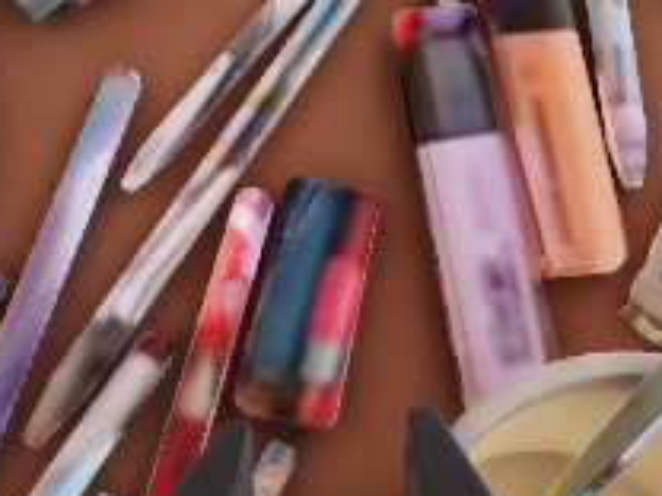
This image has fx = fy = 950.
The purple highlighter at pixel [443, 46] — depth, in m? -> 0.264
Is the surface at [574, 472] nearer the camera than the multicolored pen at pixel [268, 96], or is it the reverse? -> surface at [574, 472]
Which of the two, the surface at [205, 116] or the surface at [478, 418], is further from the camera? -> surface at [205, 116]
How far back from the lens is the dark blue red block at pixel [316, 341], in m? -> 0.234
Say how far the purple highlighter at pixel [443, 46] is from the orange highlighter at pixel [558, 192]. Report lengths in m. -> 0.053
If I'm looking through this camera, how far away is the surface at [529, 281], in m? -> 0.239
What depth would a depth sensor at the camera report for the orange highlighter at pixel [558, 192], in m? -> 0.248
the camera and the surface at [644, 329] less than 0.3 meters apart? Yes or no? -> Yes
